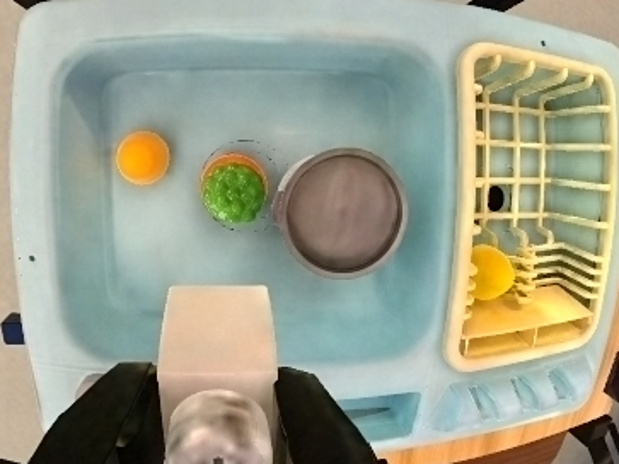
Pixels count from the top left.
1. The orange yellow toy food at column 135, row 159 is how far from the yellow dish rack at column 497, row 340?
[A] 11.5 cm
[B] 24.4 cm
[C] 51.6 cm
B
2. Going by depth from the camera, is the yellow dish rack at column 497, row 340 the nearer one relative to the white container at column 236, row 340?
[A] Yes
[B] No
B
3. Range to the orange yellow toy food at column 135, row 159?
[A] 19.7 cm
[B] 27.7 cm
A
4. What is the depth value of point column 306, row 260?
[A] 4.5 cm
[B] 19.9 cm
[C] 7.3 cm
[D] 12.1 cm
B
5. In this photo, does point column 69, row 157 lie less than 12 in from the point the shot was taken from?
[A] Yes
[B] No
A
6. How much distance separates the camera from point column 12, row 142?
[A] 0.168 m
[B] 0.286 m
A
